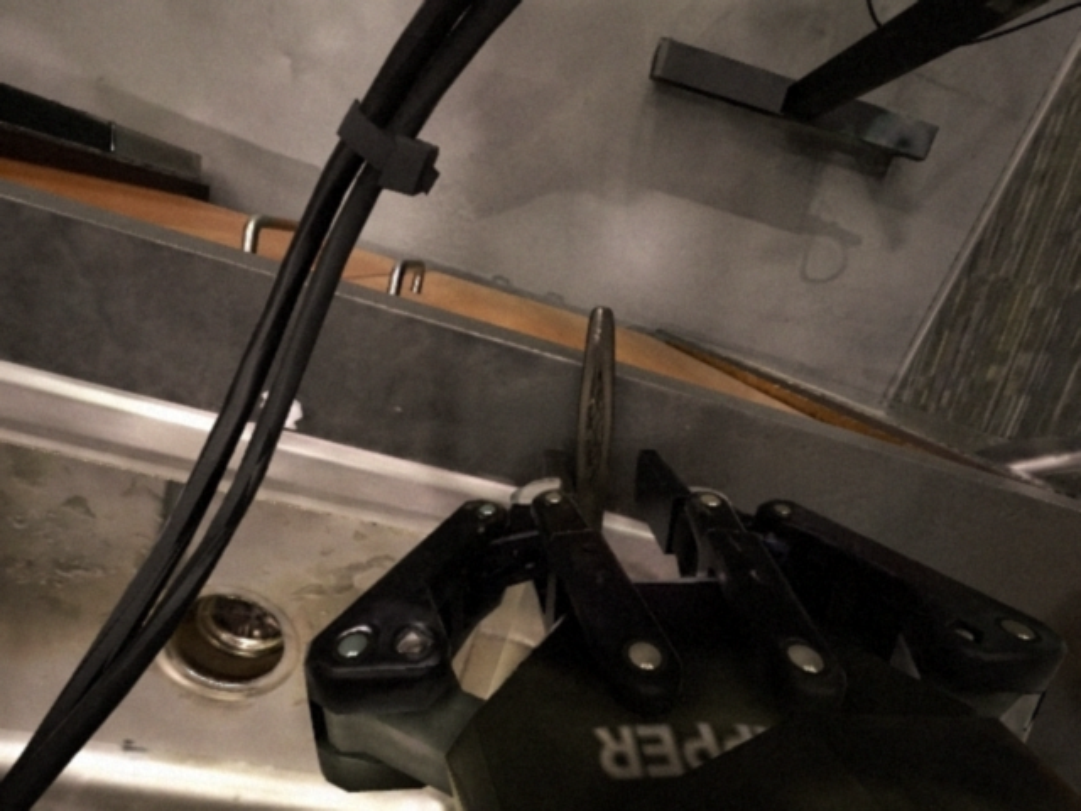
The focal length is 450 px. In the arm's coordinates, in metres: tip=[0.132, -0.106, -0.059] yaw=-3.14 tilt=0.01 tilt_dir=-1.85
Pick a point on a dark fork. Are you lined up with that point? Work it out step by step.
Dark fork: at (592, 489)
Going straight down, the gripper lands at: (595, 460)
Offset right in the picture ~ -0.001 m
Offset up in the picture ~ -0.013 m
Picture right, in the arm's axes = (cos(yaw), sin(yaw)) = (cos(-3.14), sin(-3.14)) = (-1.000, -0.002)
Picture up, in the arm's axes = (-sin(yaw), cos(yaw)) = (0.002, -1.000)
Move = offset right * picture right + offset up * picture up = -0.001 * (-1.000, -0.002) + (-0.013) * (0.002, -1.000) = (0.001, 0.013) m
New position = tip + move = (0.132, -0.106) + (0.001, 0.013) = (0.133, -0.093) m
Length of the move = sqrt(0.001**2 + 0.013**2) = 0.013 m
Lined up (within 0.02 m)? 0.013 < 0.02, so yes
